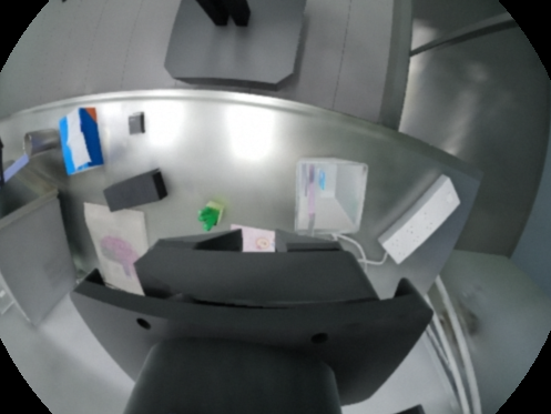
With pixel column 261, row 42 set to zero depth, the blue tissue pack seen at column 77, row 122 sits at -430 mm.
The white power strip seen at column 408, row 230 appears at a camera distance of 355 mm.
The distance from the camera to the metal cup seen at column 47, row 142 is 288 mm.
